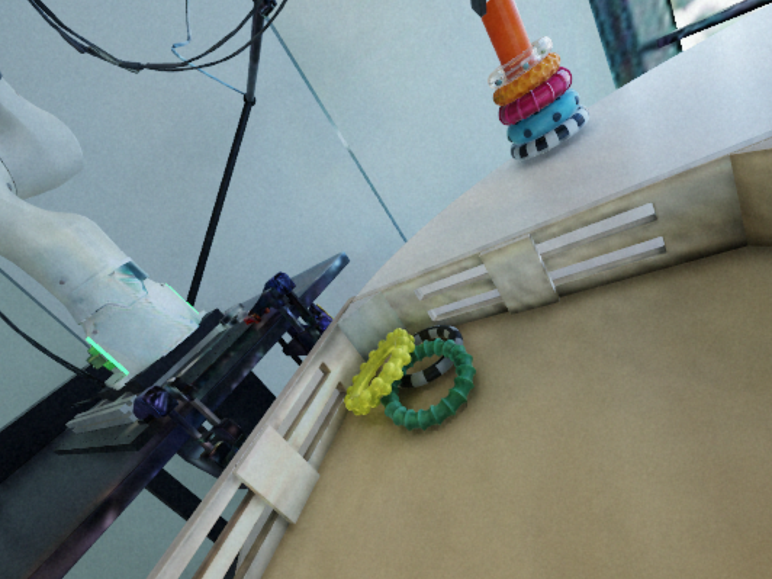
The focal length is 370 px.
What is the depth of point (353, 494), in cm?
20.6
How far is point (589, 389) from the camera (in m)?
0.172
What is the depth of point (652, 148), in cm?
34.1
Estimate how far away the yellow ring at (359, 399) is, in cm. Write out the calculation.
Actual size ≈ 6.4 cm
Opposite edges: (351, 410), (408, 335)
Size in the image = √((408 - 351)² + (410 - 335)²) = 94 px
Depth = focal length · actual size / size in the image = 370 · 6.4 / 94 = 25.2 cm
